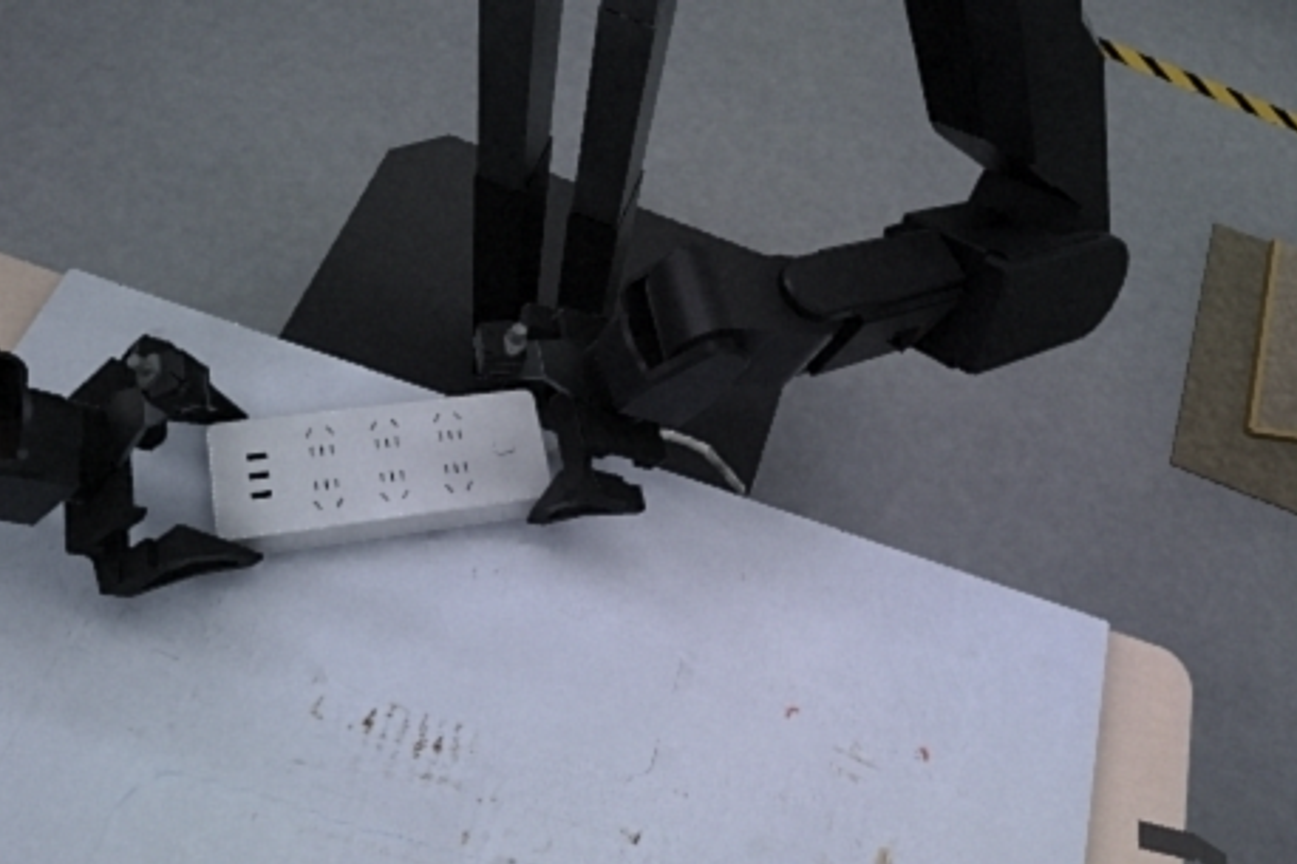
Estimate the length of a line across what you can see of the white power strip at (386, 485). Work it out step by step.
Physical size ≈ 9.0 cm
Opposite edges: (378, 405), (392, 535)
Size in the image = √((392 - 378)² + (535 - 405)²) = 131 px
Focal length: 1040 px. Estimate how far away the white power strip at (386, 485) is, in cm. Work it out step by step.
Depth = focal length × physical size / size in the image = 1040 × 9.0 / 131 = 71.5 cm
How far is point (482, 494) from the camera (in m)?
0.692
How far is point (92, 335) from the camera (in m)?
0.713
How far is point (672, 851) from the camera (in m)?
0.654
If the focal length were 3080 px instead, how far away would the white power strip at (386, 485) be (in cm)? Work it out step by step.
Depth = focal length × physical size / size in the image = 3080 × 9.0 / 131 = 211.6 cm
